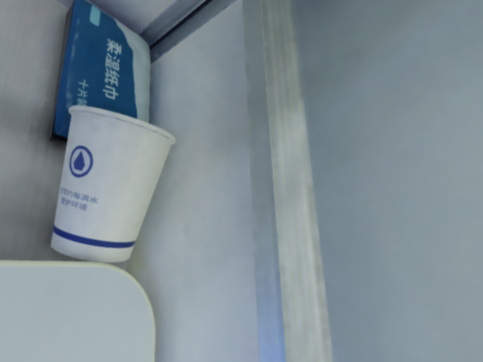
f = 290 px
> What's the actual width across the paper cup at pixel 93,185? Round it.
about 6 centimetres
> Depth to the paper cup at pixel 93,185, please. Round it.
about 17 centimetres
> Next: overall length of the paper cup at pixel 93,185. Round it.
about 9 centimetres
